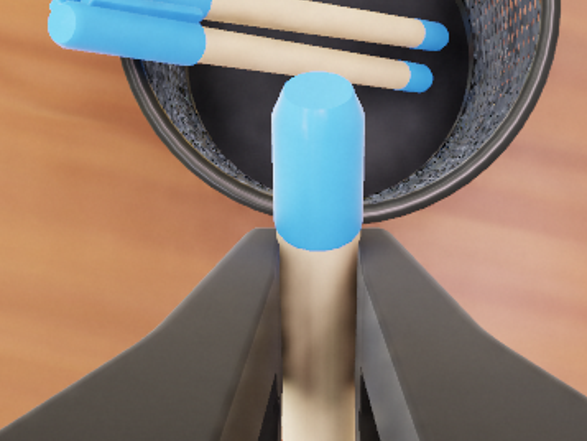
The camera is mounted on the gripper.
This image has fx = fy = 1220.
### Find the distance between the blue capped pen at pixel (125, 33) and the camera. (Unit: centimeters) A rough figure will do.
roughly 23 centimeters

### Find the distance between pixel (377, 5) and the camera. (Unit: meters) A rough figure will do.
roughly 0.34 meters

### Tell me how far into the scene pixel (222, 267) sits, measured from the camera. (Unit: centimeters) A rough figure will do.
roughly 10 centimeters

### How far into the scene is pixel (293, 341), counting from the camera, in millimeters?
roughly 116 millimeters

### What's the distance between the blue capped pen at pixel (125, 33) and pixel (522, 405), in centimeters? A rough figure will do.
roughly 18 centimeters

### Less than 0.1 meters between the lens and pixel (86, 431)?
yes

